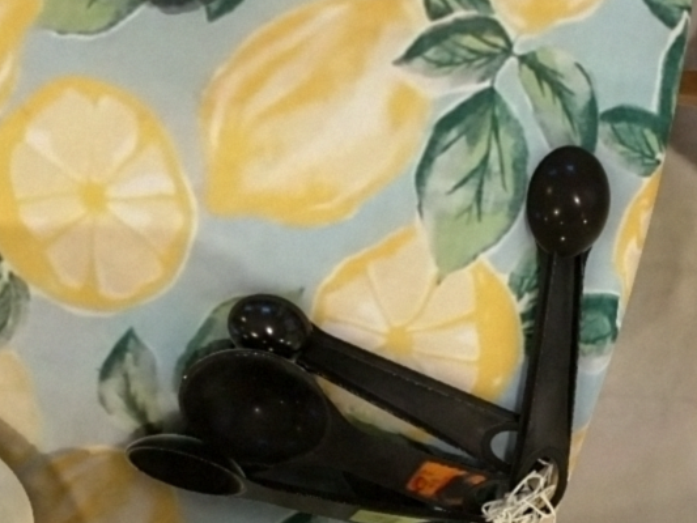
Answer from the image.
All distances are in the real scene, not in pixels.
The direct distance between point x=372, y=368 and point x=549, y=370 works out to 6 centimeters.
Point x=481, y=392 appears at a camera distance of 25 centimeters.
The range from the camera to point x=117, y=250 is 22 centimeters.
From where the picture was taken, point x=338, y=348 is about 23 centimeters away.
Point x=372, y=368 lies at roughly 24 centimeters from the camera.
The distance separating point x=538, y=51 and point x=481, y=392 is roughly 12 centimeters.
Point x=591, y=68 appears at a camera distance of 22 centimeters.
